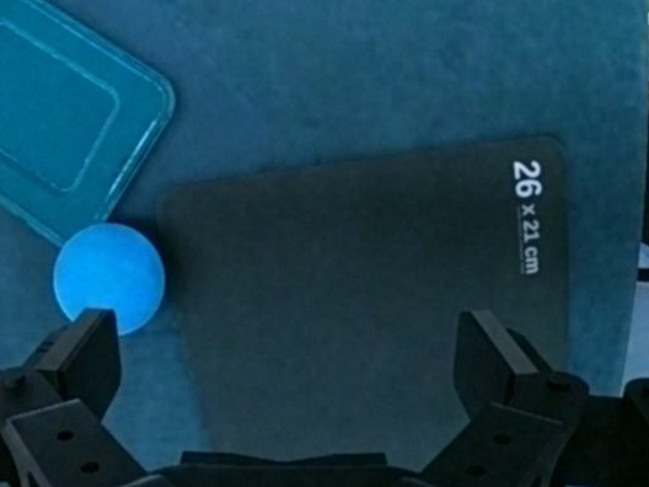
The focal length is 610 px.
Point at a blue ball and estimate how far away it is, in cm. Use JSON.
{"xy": [130, 262], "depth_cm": 30.5}
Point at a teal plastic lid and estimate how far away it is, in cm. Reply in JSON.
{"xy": [32, 117], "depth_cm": 33.9}
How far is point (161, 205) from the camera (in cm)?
35.0
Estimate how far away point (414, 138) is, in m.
0.350
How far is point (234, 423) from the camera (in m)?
0.377
